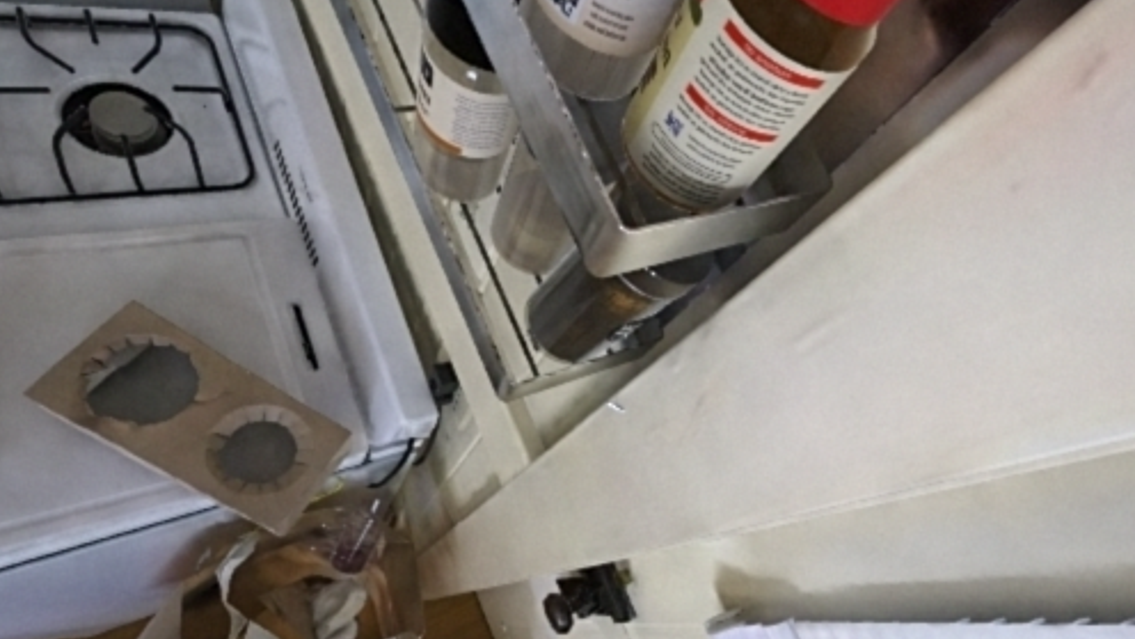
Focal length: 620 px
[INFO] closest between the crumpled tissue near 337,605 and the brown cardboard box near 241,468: The brown cardboard box.
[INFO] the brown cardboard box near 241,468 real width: 4.4in.
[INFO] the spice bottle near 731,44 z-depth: 5.7in.
